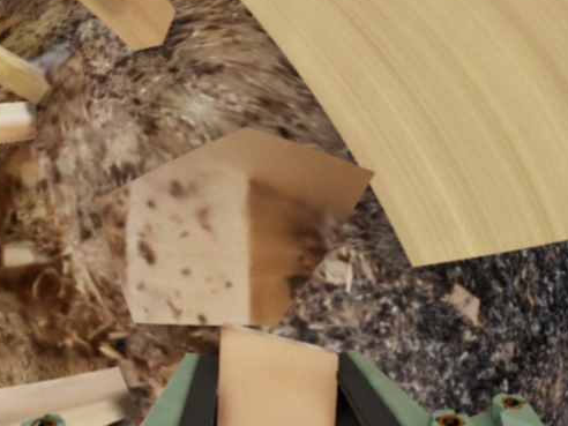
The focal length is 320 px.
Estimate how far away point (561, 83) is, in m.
0.08
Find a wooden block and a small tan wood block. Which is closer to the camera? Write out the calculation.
Wooden block: at (256, 192), depth: about 27.4 cm
Small tan wood block: at (264, 387), depth: about 9.2 cm
Compare the depths: 9.2 < 27.4
Answer: small tan wood block
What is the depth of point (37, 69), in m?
0.35
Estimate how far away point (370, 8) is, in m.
0.18
